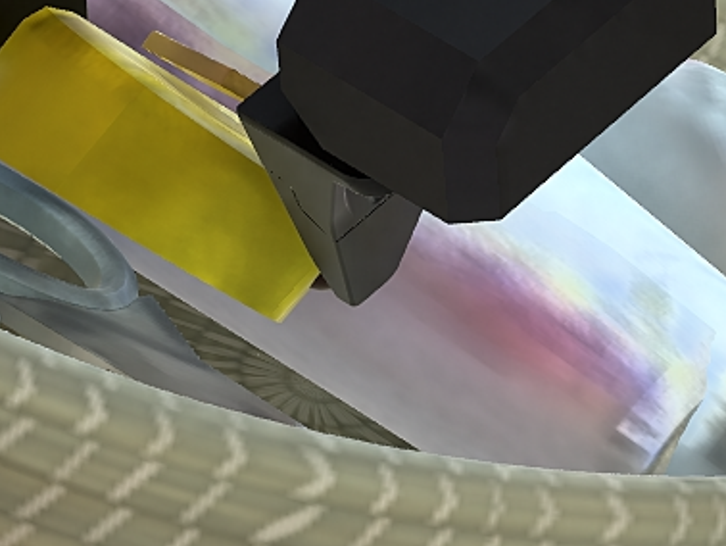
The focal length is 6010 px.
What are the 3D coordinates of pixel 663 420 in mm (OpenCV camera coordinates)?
(52, 25, 1033)

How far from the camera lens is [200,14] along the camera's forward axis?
3.525ft

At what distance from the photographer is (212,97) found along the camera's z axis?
1069 mm

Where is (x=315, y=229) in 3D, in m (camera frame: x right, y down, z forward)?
(-0.007, -0.007, 0.955)

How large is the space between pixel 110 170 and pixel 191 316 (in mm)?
155

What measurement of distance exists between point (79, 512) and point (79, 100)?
0.272ft

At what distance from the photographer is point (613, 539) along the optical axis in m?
0.921

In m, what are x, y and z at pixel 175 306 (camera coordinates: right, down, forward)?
(-0.035, 0.006, 1.122)

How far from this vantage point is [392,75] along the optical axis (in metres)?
0.890

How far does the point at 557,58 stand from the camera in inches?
34.99

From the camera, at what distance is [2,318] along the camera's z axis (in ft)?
3.432

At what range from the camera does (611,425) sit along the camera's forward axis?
1034 millimetres

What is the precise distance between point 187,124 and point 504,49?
0.097 meters

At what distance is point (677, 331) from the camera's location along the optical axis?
103.9 cm

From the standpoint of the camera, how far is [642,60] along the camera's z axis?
908mm

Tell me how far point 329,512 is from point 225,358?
20.0 cm

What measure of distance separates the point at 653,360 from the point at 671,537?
115 mm
